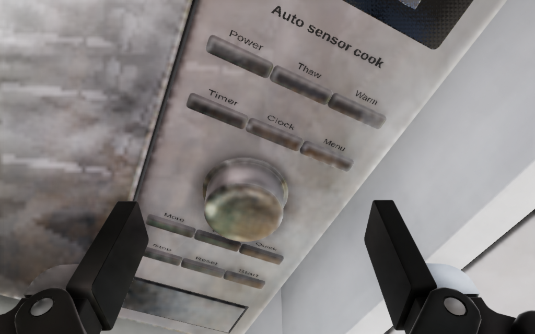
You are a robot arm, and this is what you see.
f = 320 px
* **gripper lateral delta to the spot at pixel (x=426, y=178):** 0.085 metres right.
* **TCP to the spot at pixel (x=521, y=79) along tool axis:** 0.026 metres.
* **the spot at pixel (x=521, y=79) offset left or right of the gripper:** 0.108 metres right.
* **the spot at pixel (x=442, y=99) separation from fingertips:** 0.116 metres.
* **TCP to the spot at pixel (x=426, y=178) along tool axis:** 0.029 metres.
